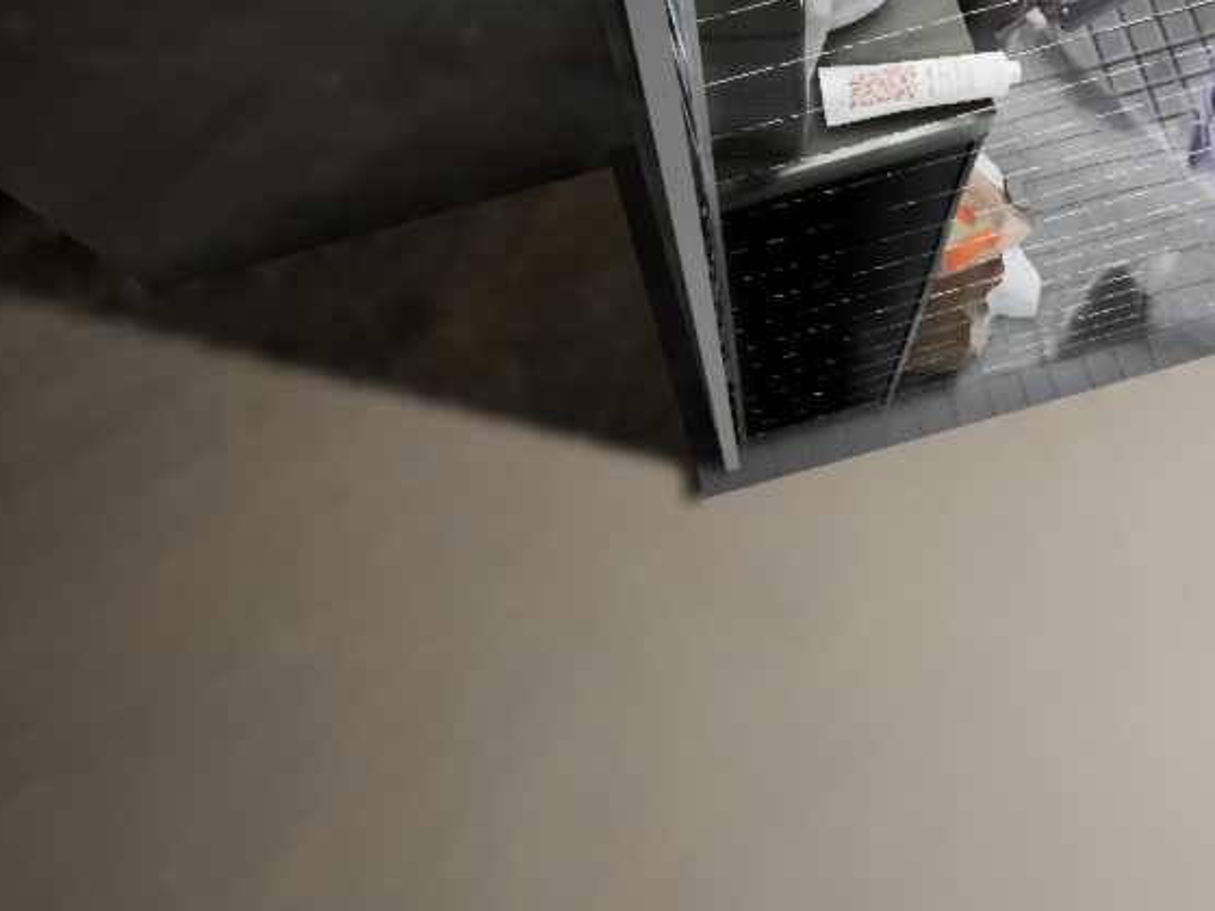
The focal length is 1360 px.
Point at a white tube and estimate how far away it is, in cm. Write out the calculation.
Position in the image: (894, 100)
Edges: (822, 97), (1019, 79)
Span in pixels = √((1019 − 822)² + (97 − 79)²) = 198 px
True span ≈ 13.6 cm
Depth = focal length × true span / span in pixels = 1360 × 13.6 / 198 = 93.4 cm
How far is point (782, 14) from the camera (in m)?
0.788
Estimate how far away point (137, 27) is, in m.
1.349
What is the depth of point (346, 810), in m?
1.789
